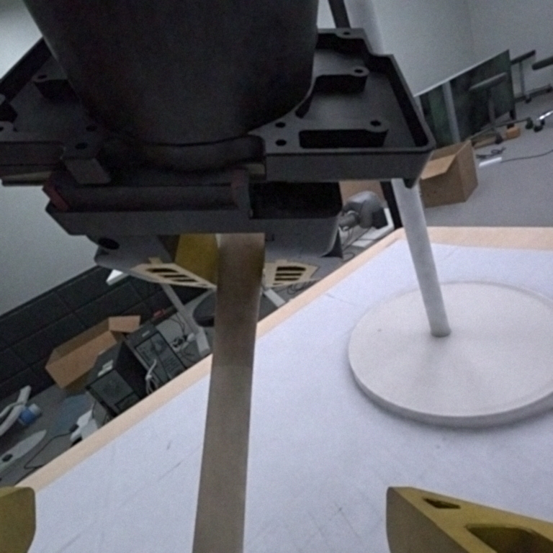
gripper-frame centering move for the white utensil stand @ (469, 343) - Right by 205 millimeters and down by 14 millimeters.
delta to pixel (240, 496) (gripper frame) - Right by 4 millimeters, down by 16 millimeters and forward by 25 millimeters.
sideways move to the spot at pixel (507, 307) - Right by 260 millimeters.
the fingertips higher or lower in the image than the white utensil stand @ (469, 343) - Lower.
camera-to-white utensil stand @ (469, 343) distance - 283 millimeters.
